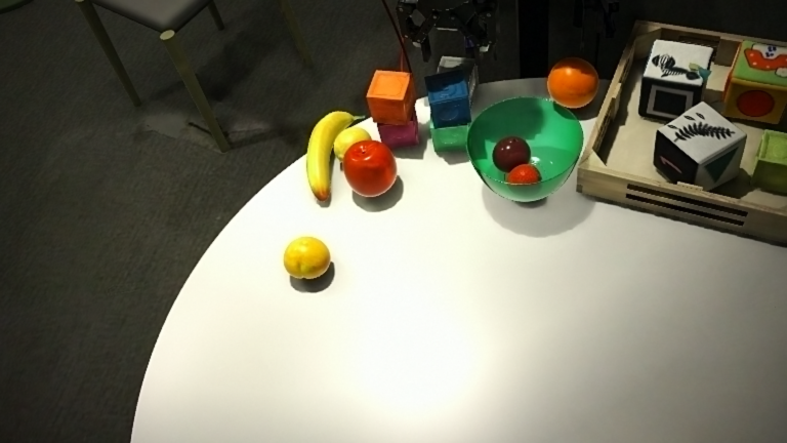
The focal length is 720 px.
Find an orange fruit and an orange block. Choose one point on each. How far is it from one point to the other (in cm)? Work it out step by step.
Orange fruit: pixel (565, 85), depth ≈ 102.6 cm
Orange block: pixel (381, 97), depth ≈ 100.2 cm
Gap in the image plane ≈ 26.2 cm
Depth gap = 102.6 − 100.2 = 2.4 cm
Distance = √(gap in the image plane² + depth gap²) = √(26.2² + 2.4²) = 26.3 cm
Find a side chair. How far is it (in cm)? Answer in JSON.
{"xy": [151, 16], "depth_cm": 190.8}
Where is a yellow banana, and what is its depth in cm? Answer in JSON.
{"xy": [315, 156], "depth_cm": 105.2}
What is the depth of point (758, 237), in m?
0.90
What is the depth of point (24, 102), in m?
2.51
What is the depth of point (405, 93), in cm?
100.1
